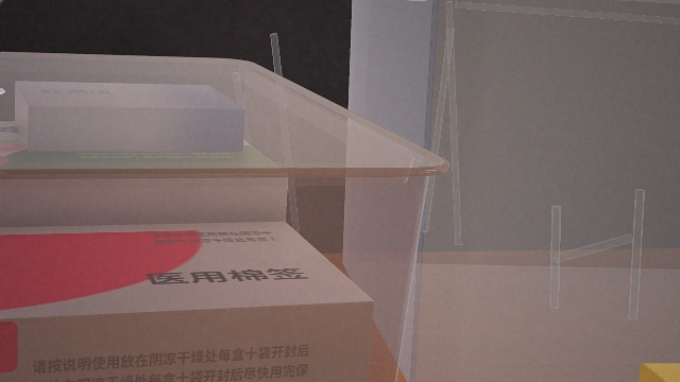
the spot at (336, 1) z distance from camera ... 55.9 centimeters
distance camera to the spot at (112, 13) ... 52.7 centimeters
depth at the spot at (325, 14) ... 55.7 centimeters
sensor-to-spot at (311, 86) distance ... 55.7 centimeters
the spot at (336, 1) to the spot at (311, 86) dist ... 4.3 centimeters
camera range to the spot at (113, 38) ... 52.8 centimeters
